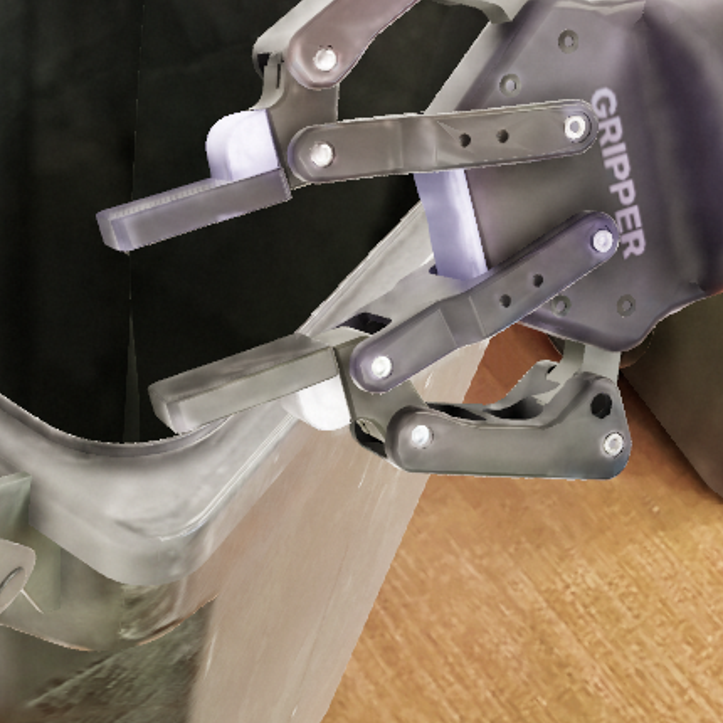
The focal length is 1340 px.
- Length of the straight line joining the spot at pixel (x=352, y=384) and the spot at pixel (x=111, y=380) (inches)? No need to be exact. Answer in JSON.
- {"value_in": 41}
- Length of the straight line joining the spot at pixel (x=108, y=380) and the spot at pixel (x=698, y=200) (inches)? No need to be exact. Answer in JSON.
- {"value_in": 41}
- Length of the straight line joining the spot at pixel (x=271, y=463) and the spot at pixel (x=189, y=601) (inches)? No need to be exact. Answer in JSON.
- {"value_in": 5}
